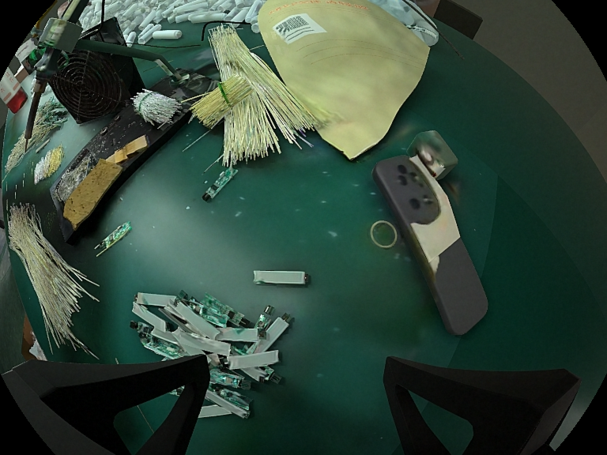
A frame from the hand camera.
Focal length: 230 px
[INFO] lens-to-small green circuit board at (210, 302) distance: 14.2cm
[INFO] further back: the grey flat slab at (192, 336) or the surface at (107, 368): the grey flat slab at (192, 336)
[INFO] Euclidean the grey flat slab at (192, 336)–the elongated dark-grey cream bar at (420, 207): 19.0cm
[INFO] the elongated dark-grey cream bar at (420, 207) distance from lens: 16.8cm
